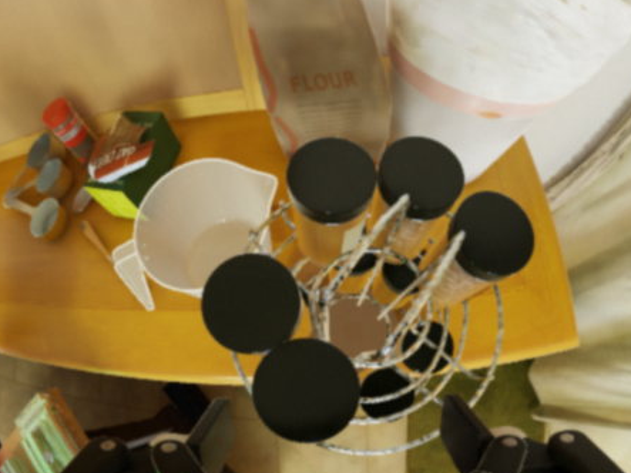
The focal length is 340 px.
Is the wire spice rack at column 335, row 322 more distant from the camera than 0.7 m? no
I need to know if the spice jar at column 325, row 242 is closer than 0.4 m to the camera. yes
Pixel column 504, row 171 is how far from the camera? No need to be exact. approx. 0.44 m
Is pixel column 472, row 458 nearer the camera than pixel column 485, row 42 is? yes
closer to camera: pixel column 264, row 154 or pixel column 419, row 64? pixel column 419, row 64
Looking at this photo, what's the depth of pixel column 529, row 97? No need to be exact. approx. 0.22 m
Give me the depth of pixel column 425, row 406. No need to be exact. approx. 1.07 m
